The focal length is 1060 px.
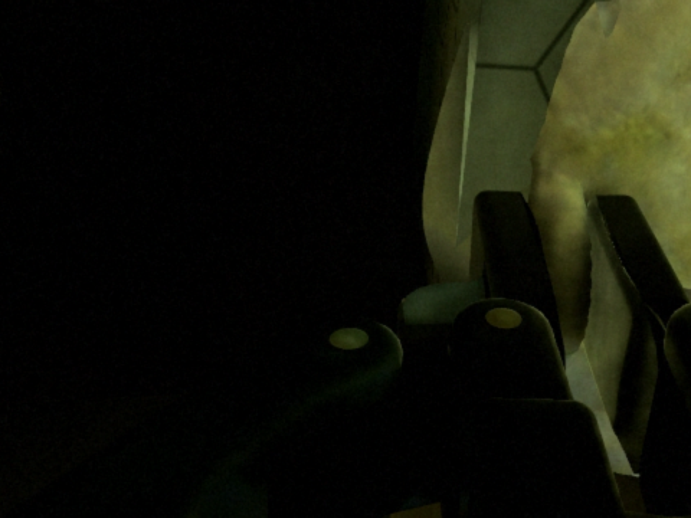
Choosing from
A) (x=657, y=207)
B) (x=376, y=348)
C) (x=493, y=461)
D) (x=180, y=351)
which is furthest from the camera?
(x=180, y=351)

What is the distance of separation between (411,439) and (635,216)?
0.06m

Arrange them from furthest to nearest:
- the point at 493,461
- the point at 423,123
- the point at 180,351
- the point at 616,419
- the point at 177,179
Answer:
1. the point at 180,351
2. the point at 177,179
3. the point at 423,123
4. the point at 616,419
5. the point at 493,461

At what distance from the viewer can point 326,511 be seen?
0.408 feet

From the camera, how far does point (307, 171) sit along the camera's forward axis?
34.6cm

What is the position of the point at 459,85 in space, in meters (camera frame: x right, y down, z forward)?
(0.023, -0.034, 0.209)

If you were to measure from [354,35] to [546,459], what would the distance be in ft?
0.81

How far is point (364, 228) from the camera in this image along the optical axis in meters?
0.35

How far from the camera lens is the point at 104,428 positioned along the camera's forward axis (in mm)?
576

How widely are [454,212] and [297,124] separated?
0.442 ft

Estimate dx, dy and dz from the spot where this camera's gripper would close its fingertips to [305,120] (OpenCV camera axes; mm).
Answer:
(-45, -43, 169)

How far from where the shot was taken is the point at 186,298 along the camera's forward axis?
1.210 feet

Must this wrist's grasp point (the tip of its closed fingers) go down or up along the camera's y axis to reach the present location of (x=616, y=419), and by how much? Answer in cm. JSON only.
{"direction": "down", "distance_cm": 2.3}

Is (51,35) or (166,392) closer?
(51,35)

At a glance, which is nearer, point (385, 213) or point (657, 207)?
point (657, 207)

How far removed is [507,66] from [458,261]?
0.04m

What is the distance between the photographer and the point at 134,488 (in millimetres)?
96

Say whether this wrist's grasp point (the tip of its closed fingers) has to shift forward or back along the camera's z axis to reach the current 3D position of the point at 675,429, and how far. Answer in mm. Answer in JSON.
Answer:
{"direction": "back", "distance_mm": 42}

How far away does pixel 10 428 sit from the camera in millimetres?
583

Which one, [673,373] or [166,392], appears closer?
[673,373]

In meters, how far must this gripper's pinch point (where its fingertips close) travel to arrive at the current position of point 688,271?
0.03

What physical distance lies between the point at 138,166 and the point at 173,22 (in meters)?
0.05

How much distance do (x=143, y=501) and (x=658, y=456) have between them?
0.223 ft

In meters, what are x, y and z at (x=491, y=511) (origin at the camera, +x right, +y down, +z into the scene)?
(0.012, 0.021, 0.090)

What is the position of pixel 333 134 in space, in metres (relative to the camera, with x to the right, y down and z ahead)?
(-0.004, -0.040, 0.340)

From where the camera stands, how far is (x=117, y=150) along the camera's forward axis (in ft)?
1.13

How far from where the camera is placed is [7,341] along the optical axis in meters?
0.38
